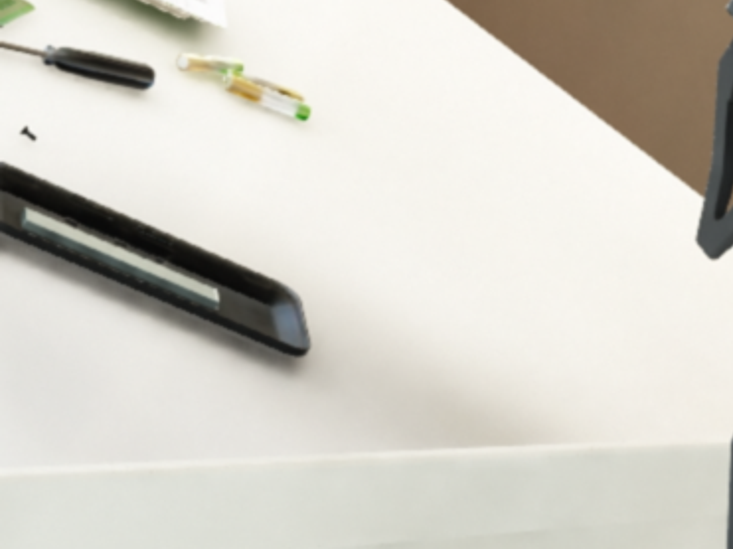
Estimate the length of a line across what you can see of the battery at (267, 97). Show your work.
Physical span: about 4.2 cm
Endpoints: (225, 81), (310, 114)
Span in the image = sqrt((310 - 225)^2 + (114 - 81)^2) = 91 px
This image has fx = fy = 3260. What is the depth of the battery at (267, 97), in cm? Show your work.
Distance = focal length * physical span / span in the image = 3260 * 4.2 / 91 = 150.5 cm
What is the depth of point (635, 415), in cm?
135.4
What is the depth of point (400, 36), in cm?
169.2
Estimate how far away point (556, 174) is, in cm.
161.6
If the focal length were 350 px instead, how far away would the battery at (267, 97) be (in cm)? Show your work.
Distance = focal length * physical span / span in the image = 350 * 4.2 / 91 = 16.2 cm
